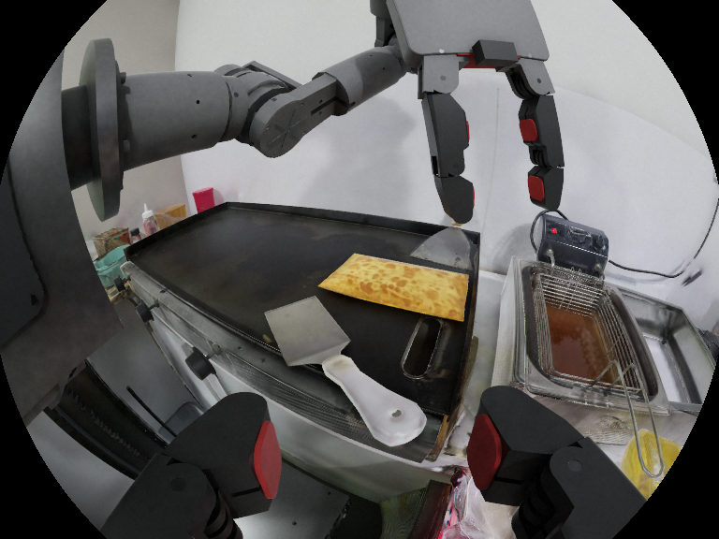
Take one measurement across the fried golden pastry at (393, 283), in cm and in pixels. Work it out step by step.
Actual size ~ 20.2 cm
Endpoints: (334, 272), (466, 298)
Size in the image = sqrt((466 - 334)**2 + (298 - 272)**2) = 135 px
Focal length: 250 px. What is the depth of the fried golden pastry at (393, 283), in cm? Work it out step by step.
Depth = focal length * actual size / size in the image = 250 * 20.2 / 135 = 37.4 cm
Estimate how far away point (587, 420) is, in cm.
18.6
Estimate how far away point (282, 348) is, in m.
0.269
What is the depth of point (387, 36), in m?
0.317
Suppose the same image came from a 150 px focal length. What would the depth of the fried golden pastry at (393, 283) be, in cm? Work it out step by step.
Depth = focal length * actual size / size in the image = 150 * 20.2 / 135 = 22.4 cm
